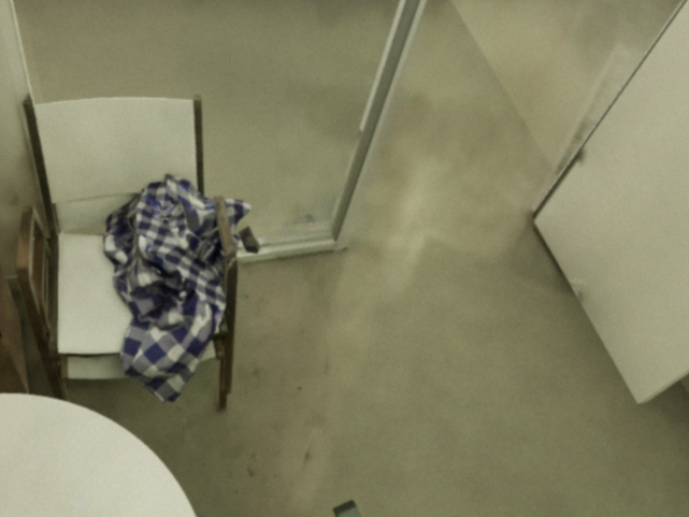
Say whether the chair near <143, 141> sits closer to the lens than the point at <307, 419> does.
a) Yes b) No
a)
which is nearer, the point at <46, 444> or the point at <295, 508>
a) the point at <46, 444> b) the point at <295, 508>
a)
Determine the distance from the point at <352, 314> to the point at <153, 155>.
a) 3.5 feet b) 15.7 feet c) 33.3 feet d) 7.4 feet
a)
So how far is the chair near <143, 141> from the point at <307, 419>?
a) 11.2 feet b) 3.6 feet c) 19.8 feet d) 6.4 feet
b)
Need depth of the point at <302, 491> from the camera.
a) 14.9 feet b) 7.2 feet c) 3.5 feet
b)
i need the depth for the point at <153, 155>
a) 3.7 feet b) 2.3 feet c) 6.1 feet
c)
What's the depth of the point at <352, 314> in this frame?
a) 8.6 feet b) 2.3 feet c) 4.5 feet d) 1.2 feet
a)
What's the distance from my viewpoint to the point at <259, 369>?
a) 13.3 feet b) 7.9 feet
b)
